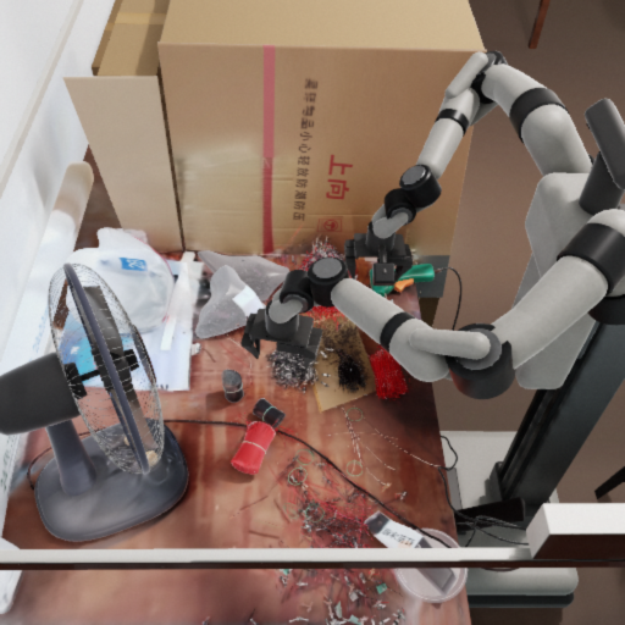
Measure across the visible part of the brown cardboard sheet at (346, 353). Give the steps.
Physical size ≈ 10.9 cm
Edges: (318, 361), (364, 349)
Size in pixels = sqrt((364 - 318)^2 + (361 - 349)^2) = 48 px
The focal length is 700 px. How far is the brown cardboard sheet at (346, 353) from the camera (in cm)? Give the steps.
Depth = focal length * physical size / size in pixels = 700 * 10.9 / 48 = 159.0 cm
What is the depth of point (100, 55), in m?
2.106
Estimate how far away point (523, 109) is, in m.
1.191
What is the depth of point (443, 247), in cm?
175.2
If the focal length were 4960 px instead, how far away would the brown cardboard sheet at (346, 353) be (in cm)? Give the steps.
Depth = focal length * physical size / size in pixels = 4960 * 10.9 / 48 = 1126.3 cm
